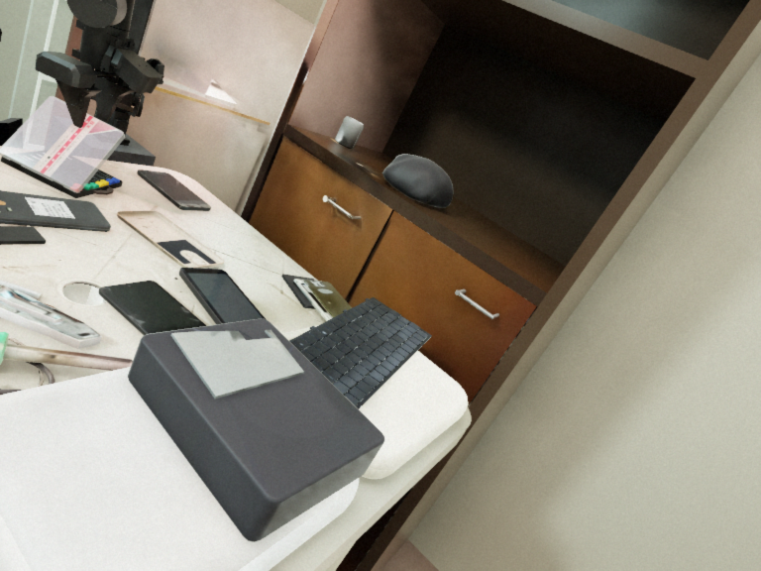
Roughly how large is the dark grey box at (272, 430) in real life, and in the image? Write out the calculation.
Real size: about 18.5 cm
Opposite edges: (196, 327), (323, 499)
Size in pixels = sqrt((323 - 196)^2 + (499 - 327)^2) = 214 px
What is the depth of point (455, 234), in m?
0.83
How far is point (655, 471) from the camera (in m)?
1.06
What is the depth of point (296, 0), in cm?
133.0
